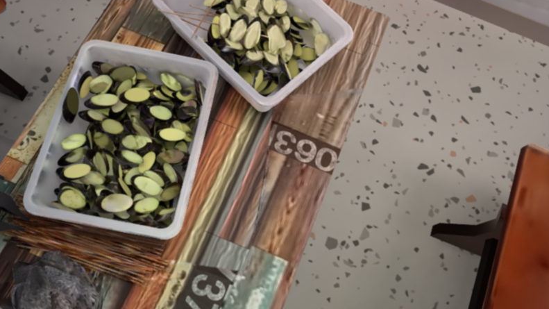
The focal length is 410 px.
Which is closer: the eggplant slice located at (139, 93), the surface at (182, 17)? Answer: The eggplant slice located at (139, 93)
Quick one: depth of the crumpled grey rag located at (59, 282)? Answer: 61.9 centimetres
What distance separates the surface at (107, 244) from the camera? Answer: 66.9 centimetres
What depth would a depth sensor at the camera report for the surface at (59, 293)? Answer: 60.5 centimetres
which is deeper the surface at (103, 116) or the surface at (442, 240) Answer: The surface at (442, 240)
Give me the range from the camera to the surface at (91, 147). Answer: 69.1 centimetres
